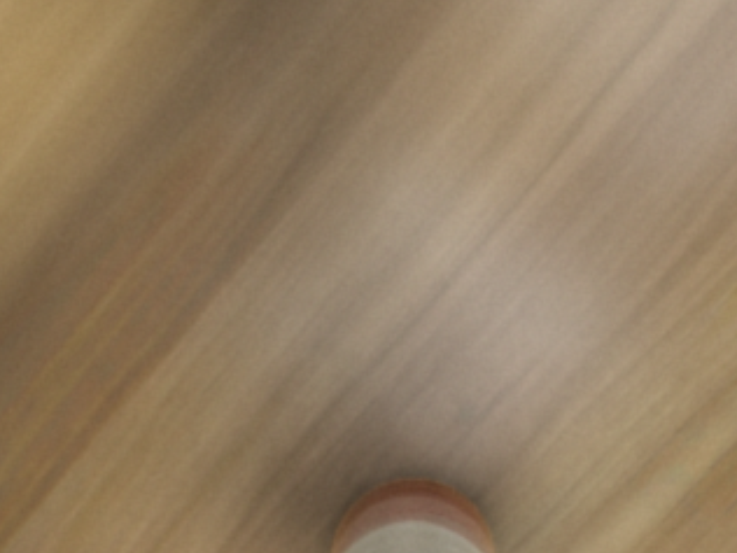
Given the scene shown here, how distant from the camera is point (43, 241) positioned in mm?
273

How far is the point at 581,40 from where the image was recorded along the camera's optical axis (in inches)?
9.97

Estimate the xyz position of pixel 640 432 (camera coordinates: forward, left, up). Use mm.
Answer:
(235, -146, -85)

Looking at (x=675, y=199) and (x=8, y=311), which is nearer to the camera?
(x=675, y=199)

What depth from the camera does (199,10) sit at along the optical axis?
27.3 cm

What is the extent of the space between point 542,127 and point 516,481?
7.28 inches

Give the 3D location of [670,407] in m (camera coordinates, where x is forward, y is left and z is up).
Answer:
(0.235, -0.162, -0.071)

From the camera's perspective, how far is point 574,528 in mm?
235

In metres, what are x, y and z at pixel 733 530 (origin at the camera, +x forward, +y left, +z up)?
(0.227, -0.198, -0.138)

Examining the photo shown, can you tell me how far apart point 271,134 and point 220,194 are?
41 mm

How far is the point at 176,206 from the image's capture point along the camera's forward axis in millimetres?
268

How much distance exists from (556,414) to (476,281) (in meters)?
0.082

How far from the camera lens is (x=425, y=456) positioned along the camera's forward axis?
246 mm

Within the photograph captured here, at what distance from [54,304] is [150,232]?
0.064 meters

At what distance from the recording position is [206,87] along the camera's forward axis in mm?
270

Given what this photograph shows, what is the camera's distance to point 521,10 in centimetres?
25.7

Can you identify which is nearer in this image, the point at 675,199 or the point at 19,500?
the point at 675,199

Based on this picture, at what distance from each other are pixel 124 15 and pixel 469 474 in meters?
0.294

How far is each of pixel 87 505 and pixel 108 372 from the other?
7.4cm

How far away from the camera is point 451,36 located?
0.260 m
